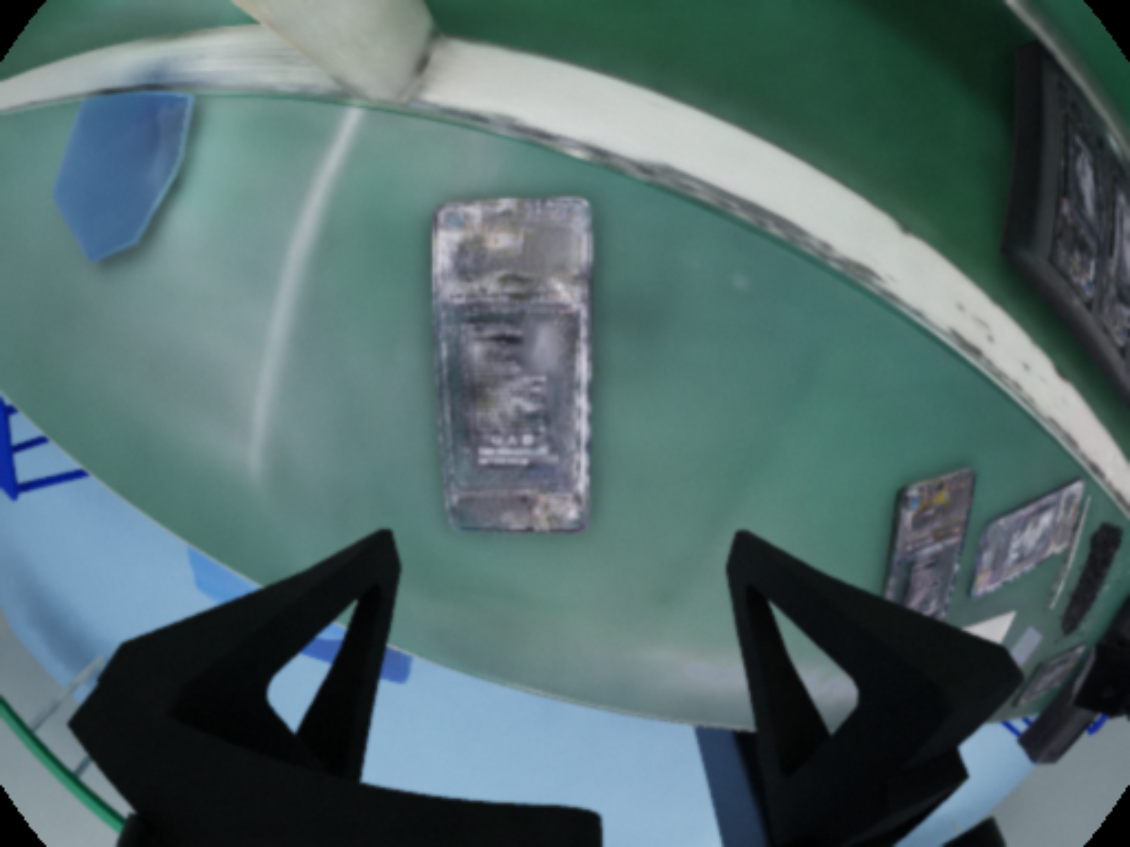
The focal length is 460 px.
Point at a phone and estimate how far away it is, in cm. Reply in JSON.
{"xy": [510, 481], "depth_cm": 22.6}
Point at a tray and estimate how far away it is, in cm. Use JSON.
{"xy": [1033, 234], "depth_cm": 16.9}
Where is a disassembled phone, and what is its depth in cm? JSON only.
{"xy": [919, 579], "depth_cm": 24.2}
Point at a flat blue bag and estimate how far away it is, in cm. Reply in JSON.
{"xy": [144, 157], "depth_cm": 16.9}
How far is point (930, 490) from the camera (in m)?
0.23
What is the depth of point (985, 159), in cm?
18.6
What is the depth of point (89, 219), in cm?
17.3
